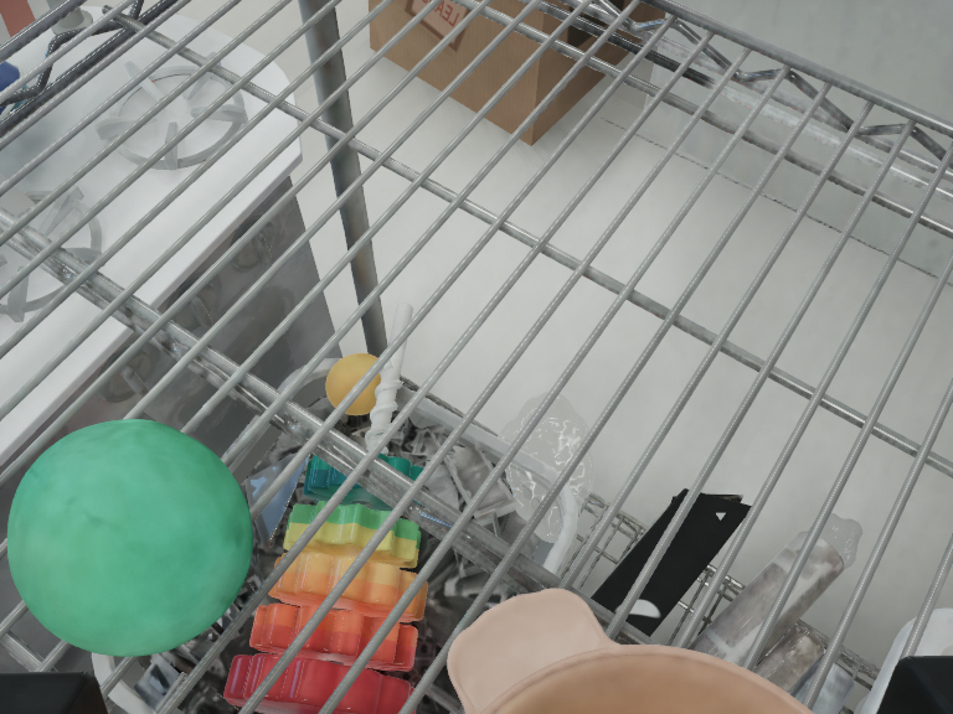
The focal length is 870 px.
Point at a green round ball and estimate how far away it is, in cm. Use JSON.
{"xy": [119, 492], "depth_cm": 23.2}
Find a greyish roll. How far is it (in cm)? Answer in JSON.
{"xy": [789, 668], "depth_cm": 77.6}
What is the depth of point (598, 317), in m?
1.19
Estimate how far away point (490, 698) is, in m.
0.21
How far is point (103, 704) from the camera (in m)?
0.05
